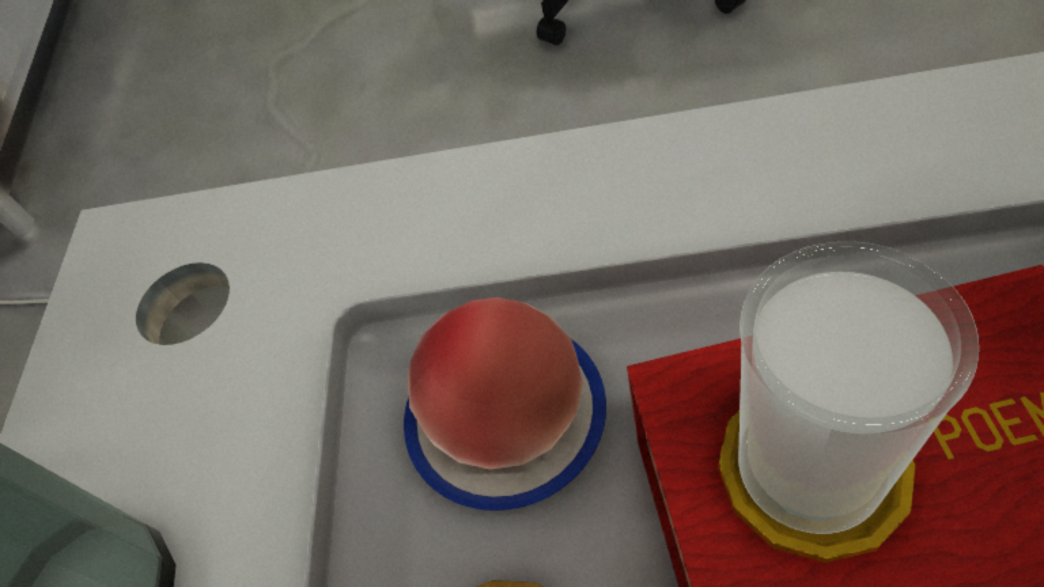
less depth (the red sphere located at x=481, y=404 vs the black office chair located at x=545, y=30) = the red sphere
the red sphere located at x=481, y=404 span across = 76 mm
